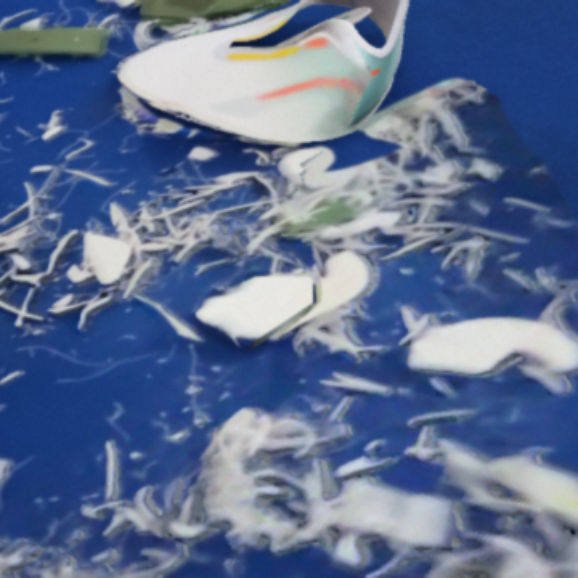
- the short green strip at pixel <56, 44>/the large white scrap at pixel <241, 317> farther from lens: The short green strip
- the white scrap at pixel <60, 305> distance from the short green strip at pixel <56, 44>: 41 cm
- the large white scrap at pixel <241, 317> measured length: 10 cm
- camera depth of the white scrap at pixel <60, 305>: 89 cm
